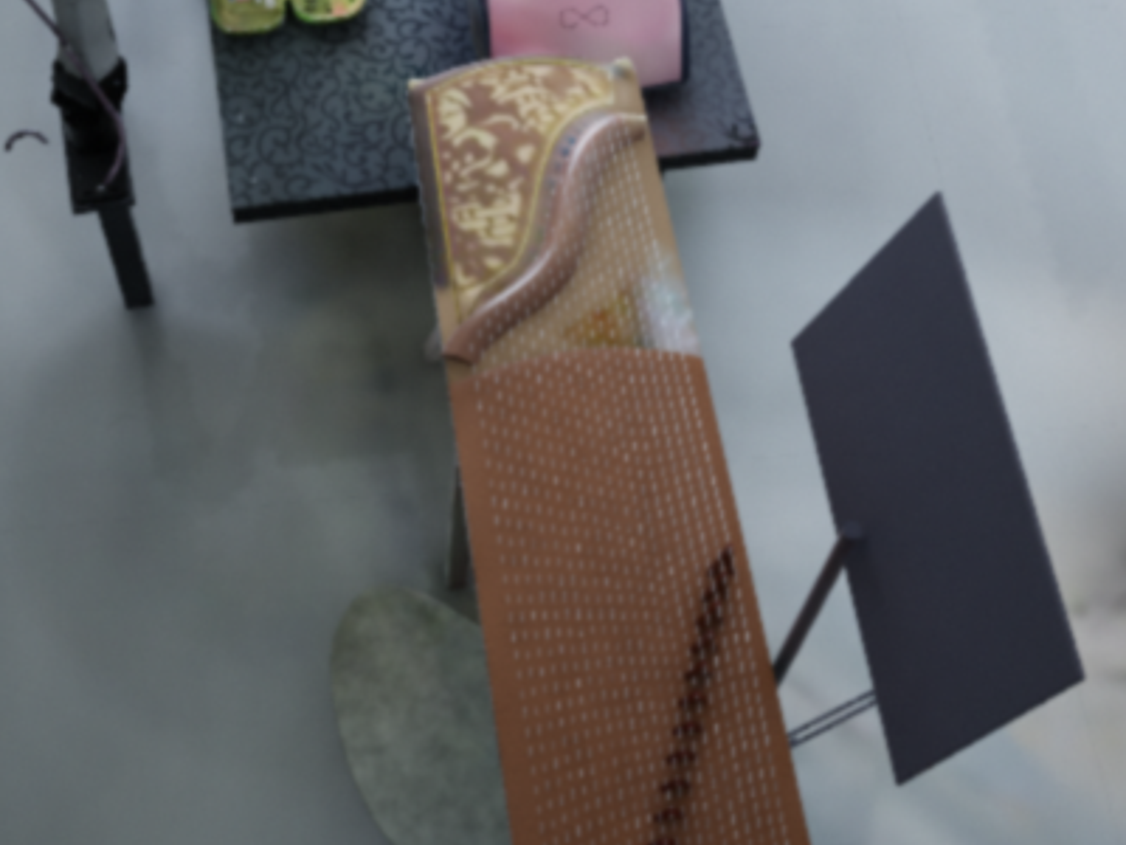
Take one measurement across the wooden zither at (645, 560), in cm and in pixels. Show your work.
True span ≈ 30.0 cm
Endpoints: (475, 595), (742, 541)
Span in the image = √((742 − 475)² + (595 − 541)²) = 272 px
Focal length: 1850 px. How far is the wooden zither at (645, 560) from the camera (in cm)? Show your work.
Depth = focal length × true span / span in the image = 1850 × 30.0 / 272 = 204.0 cm
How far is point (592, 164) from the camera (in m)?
2.298
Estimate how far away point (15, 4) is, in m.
3.097
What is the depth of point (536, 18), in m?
2.480
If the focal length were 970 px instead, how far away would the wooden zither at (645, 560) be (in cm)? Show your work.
Depth = focal length × true span / span in the image = 970 × 30.0 / 272 = 107.0 cm
